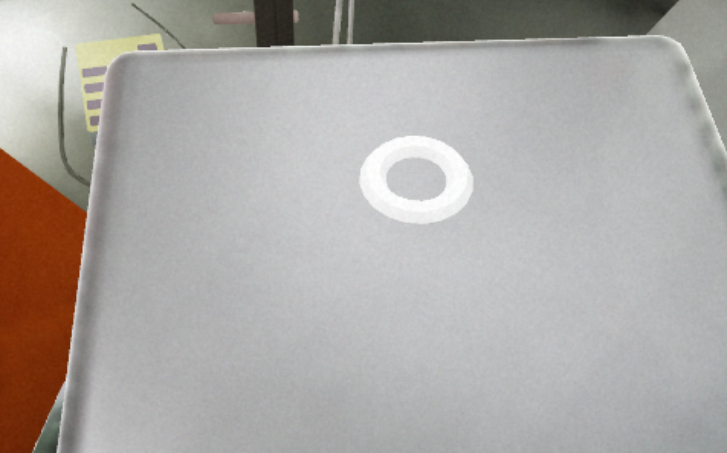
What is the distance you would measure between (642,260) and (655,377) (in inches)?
0.57

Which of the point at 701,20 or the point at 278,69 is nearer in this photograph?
the point at 278,69

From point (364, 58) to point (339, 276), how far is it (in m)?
0.034

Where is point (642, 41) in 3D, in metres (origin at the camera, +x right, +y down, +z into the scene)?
(0.036, -0.024, 0.130)

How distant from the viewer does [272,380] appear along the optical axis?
0.099 meters

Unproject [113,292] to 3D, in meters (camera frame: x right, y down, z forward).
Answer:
(-0.026, 0.007, 0.105)

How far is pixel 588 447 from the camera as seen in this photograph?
3.75 inches

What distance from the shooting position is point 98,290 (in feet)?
0.345

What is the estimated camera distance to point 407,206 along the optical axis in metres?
0.111

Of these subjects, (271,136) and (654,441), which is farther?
(271,136)

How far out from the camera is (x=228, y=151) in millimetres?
117

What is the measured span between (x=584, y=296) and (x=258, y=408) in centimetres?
3.6

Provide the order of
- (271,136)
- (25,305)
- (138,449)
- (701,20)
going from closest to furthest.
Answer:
(138,449)
(271,136)
(701,20)
(25,305)

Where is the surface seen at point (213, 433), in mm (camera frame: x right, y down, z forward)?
(-14, 20, 95)

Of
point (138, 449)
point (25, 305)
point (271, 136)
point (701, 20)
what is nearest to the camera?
point (138, 449)

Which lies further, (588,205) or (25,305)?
(25,305)

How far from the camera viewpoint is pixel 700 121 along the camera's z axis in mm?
122

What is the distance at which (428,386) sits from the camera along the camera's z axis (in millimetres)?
99

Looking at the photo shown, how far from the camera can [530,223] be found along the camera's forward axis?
0.366ft

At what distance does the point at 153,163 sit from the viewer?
116 millimetres

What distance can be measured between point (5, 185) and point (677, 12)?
1.065 m
